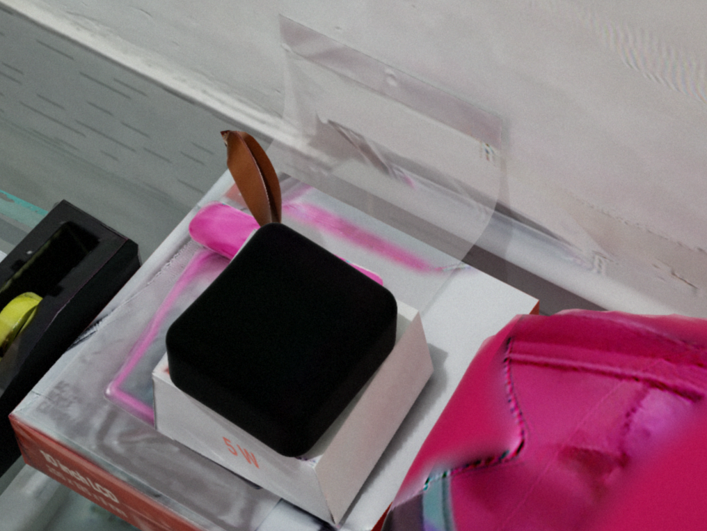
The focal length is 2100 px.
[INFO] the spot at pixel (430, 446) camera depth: 1013 mm
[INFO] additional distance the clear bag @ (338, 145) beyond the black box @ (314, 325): 183 mm
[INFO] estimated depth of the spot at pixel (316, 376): 969 mm
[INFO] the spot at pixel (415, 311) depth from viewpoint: 1041 mm
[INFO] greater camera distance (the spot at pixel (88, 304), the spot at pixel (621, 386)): the spot at pixel (88, 304)
